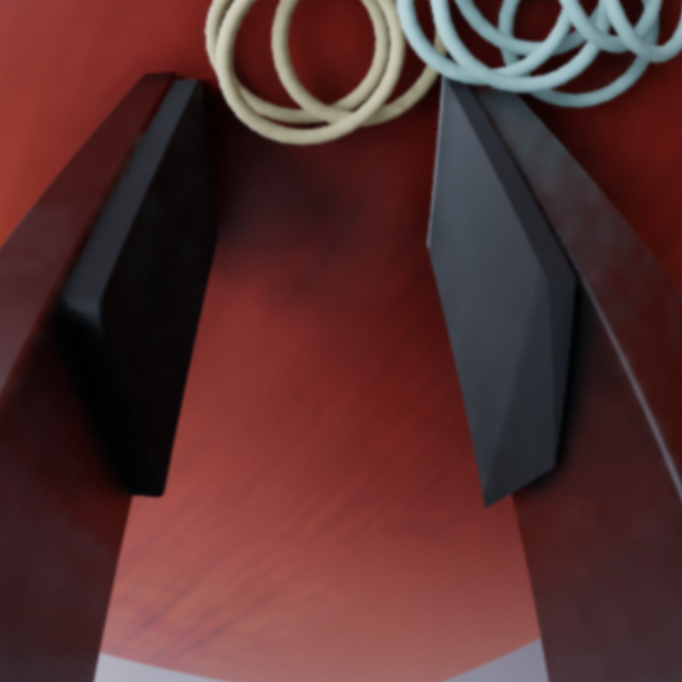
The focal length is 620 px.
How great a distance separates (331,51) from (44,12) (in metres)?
0.034

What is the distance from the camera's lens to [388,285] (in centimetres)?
8.9

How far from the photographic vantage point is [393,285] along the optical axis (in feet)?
0.291

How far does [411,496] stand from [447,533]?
2.1cm

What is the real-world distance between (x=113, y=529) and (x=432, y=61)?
0.053 metres

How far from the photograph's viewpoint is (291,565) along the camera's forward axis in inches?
5.95

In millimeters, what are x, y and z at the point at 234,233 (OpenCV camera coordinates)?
(-14, -14, 81)

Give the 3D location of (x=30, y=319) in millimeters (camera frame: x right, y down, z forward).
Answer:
(-19, -1, 34)

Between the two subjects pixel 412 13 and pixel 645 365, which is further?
pixel 412 13

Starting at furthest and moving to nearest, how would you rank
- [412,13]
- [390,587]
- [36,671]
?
1. [390,587]
2. [412,13]
3. [36,671]

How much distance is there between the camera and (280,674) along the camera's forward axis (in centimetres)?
22.7

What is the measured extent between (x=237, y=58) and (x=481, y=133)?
30mm

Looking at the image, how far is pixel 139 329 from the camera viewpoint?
45 millimetres

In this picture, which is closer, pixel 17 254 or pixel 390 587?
pixel 17 254

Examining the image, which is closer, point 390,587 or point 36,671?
point 36,671

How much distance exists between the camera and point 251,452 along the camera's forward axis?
0.380ft

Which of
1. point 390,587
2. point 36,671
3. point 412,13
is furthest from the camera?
point 390,587

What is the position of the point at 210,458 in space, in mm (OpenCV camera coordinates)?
(-25, 23, 117)

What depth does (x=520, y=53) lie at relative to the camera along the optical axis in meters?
0.061

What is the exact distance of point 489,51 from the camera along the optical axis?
0.213 feet

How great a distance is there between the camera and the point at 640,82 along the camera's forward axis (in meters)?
0.068

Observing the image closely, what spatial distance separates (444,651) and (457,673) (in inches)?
1.45

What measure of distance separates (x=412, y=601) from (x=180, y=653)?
0.319 feet
